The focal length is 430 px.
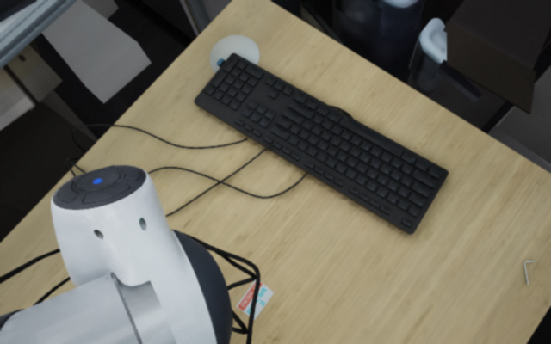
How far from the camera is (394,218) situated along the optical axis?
672 mm

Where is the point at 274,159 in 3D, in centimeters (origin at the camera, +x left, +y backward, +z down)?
(0.2, -74.7, -2.2)

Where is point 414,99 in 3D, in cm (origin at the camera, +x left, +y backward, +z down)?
(-24.6, -75.4, -12.9)

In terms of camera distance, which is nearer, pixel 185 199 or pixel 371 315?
pixel 371 315

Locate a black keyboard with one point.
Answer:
(300, 116)

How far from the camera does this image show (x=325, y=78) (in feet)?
2.58

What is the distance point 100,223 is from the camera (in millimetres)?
299

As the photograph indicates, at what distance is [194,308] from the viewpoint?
0.929 ft

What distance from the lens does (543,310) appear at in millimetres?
629

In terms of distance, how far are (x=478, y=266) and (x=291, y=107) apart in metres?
0.40

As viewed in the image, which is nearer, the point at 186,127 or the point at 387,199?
the point at 387,199

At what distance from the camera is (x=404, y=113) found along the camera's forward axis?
748 millimetres

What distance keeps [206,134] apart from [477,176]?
470 millimetres

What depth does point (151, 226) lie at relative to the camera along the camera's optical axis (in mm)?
310

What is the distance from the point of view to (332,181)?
2.301 ft

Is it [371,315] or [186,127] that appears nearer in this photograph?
[371,315]

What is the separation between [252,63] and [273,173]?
21.5cm

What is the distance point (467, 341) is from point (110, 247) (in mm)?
554
